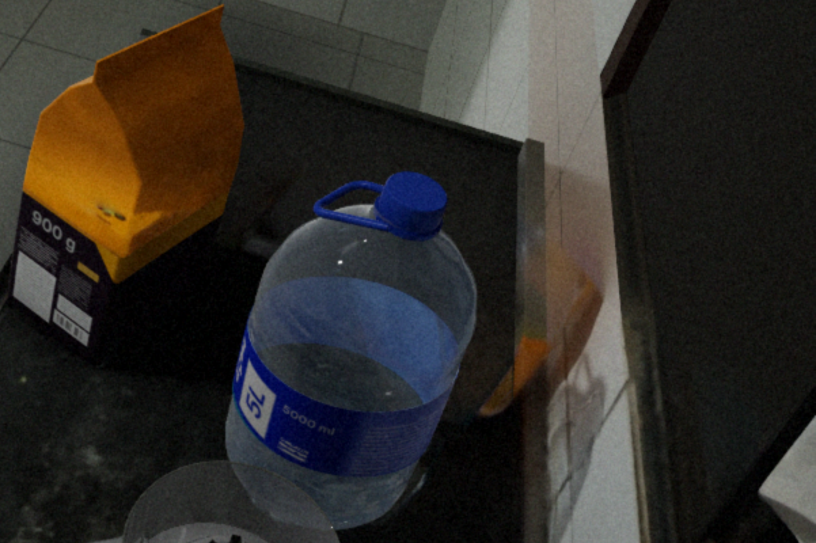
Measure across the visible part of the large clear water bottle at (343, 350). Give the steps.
True size ≈ 16.6 cm
Endpoints: (250, 313), (449, 394)
Apparent size = sqrt((449 - 250)^2 + (394 - 313)^2) = 215 px
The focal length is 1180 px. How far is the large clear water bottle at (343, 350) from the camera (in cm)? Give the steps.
Distance = focal length * true size / apparent size = 1180 * 16.6 / 215 = 91.1 cm
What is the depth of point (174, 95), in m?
0.966
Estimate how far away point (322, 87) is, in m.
1.500
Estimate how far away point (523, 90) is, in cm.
174.6
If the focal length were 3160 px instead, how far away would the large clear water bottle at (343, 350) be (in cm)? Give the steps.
Distance = focal length * true size / apparent size = 3160 * 16.6 / 215 = 244.0 cm
